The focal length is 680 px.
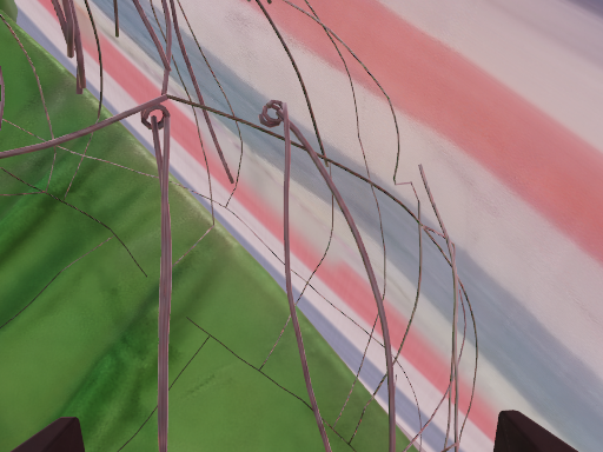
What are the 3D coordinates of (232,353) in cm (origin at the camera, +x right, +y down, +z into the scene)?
(-4.2, 7.8, 41.1)

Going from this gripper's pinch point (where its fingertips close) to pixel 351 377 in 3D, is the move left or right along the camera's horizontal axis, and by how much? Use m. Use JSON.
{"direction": "right", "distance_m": 0.032}

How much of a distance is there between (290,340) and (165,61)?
292 millimetres

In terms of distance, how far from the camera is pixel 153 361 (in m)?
0.405

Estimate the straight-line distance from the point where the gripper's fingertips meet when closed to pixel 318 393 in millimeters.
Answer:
296

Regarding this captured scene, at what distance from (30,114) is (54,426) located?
0.454 metres

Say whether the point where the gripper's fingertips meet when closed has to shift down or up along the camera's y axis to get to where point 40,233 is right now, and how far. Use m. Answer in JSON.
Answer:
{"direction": "up", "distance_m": 0.031}

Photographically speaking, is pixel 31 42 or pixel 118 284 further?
pixel 31 42

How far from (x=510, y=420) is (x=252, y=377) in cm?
31.2

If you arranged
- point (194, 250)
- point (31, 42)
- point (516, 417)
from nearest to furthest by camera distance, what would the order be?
point (516, 417) → point (194, 250) → point (31, 42)

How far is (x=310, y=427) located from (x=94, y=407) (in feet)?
0.403

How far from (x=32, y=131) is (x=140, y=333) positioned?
0.193 m

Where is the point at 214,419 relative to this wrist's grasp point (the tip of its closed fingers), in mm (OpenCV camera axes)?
(-48, 75, 275)

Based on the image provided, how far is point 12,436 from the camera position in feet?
1.228

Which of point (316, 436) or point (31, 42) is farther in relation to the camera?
point (31, 42)

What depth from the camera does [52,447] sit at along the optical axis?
0.317 feet

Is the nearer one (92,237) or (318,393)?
(318,393)

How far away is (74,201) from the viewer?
1.532ft

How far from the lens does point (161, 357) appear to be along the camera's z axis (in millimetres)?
134

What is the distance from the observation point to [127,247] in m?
0.449

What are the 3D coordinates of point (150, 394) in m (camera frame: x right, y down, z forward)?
(-0.088, 0.098, 0.393)

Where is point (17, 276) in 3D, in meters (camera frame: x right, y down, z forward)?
(-0.181, 0.032, 0.431)

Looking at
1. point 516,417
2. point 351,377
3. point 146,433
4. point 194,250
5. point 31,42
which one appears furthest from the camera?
point 31,42

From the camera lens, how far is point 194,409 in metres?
0.390

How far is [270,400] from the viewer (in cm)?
39.6

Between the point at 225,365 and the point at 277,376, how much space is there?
1.25 inches

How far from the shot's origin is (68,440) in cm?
10.4
